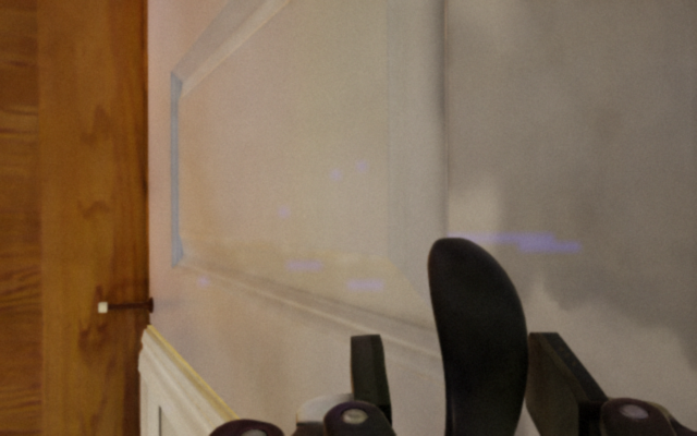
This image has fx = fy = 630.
Between point (394, 194) and point (259, 349), my fingertips are closest to point (394, 194).
Point (401, 131) sits 147 mm from the gripper's fingertips.
